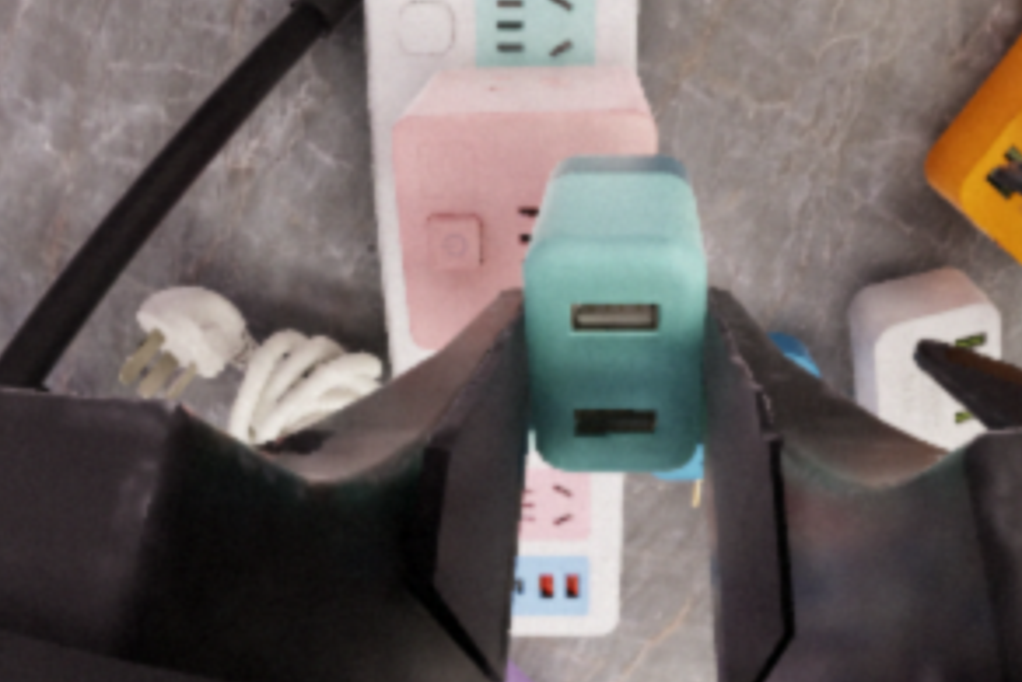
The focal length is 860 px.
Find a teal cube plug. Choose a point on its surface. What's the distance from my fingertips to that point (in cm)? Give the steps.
Where the fingertips would meet: at (620, 277), depth: about 14.2 cm
Teal cube plug: at (624, 222), depth: about 12.5 cm
Forward = object depth - fingertip depth = 12.5 - 14.2 = -1.7 cm
Right of the fingertips: about 0.0 cm
Down from the fingertips: about -0.8 cm
Total distance = sqrt(forward^2 + right^2 + down^2) = sqrt((-1.7)^2 + 0.0^2 + (-0.8)^2) = 1.9 cm
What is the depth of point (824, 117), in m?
0.278
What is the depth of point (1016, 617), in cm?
2.9
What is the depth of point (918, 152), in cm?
28.4
